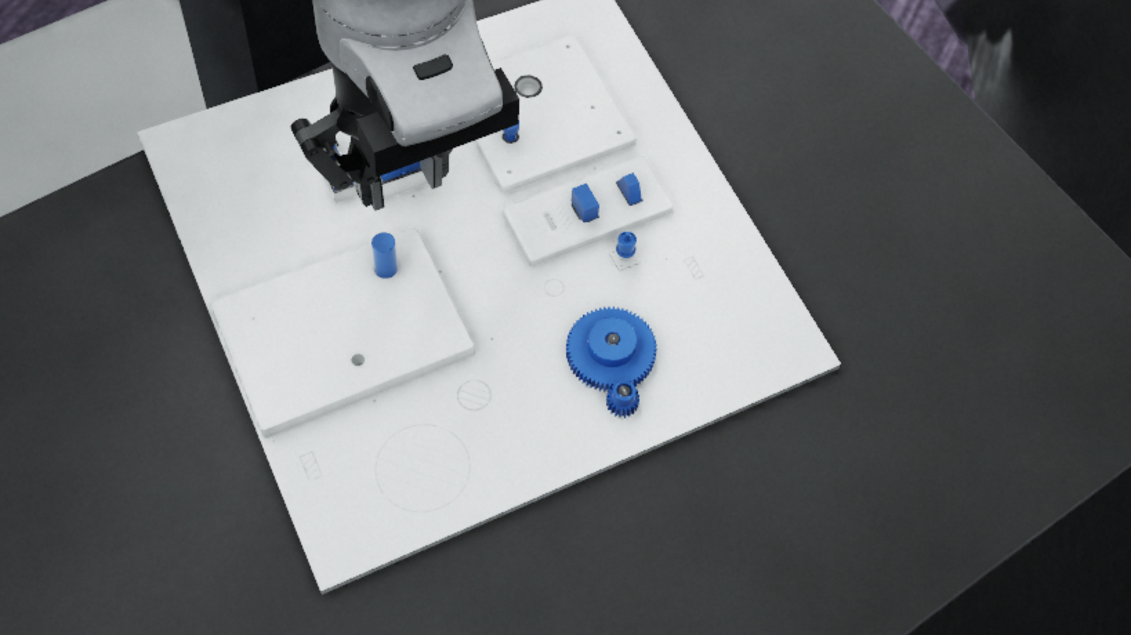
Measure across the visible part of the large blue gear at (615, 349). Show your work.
Actual size ~ 6.3 cm
Endpoints: (566, 349), (656, 349)
Size in pixels = 656 - 566 = 90 px
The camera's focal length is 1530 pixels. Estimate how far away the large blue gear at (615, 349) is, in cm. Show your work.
Depth = focal length * actual size / size in pixels = 1530 * 6.3 / 90 = 107.1 cm
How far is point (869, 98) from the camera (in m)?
1.217
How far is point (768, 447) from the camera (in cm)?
104.4
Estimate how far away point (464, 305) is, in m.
1.076
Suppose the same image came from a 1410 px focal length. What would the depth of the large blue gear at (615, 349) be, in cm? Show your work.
Depth = focal length * actual size / size in pixels = 1410 * 6.3 / 90 = 98.7 cm
